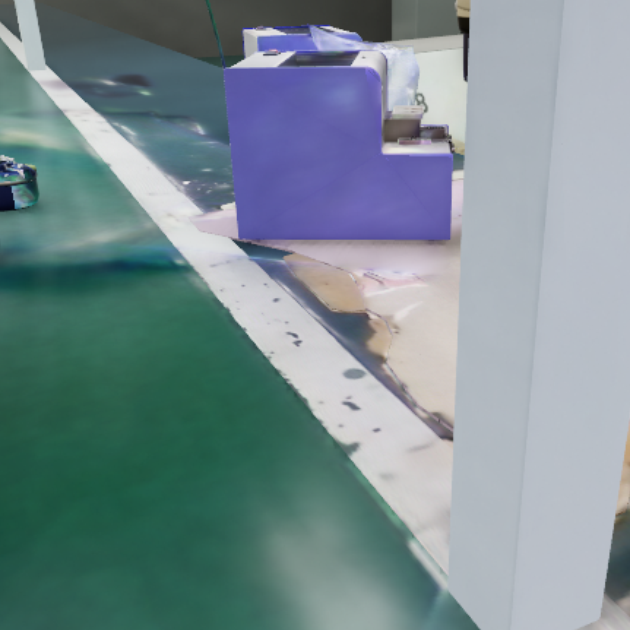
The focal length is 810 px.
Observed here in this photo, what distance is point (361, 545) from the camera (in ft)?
1.13

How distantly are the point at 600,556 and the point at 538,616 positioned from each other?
31 millimetres

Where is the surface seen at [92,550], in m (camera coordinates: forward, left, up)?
(0.352, 0.096, -0.102)

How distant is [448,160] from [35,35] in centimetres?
160.0

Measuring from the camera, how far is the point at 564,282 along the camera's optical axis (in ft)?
0.75

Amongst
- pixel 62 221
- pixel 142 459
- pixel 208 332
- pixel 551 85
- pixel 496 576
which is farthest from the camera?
pixel 62 221

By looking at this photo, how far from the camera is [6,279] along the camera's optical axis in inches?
26.46

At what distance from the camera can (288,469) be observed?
40.1cm

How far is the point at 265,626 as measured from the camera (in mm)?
305

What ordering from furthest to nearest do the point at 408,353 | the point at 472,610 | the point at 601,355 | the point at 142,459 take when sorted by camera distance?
the point at 408,353 → the point at 142,459 → the point at 472,610 → the point at 601,355

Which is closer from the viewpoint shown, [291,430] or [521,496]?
[521,496]

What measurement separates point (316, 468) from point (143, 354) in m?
0.18

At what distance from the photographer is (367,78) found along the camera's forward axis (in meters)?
0.66

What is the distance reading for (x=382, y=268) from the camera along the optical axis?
25.76 inches

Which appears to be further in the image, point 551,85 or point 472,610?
point 472,610

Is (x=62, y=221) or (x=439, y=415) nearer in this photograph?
(x=439, y=415)

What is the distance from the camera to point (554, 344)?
235 mm

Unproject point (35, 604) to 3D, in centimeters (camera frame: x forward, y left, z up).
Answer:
(32.4, 11.1, -11.5)

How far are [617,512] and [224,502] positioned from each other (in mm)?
181

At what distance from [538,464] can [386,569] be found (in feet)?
0.35

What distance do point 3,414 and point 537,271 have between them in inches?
13.66

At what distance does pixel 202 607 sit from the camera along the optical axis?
1.038ft

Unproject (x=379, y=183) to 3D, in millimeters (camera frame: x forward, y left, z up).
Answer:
(690, -55, 112)
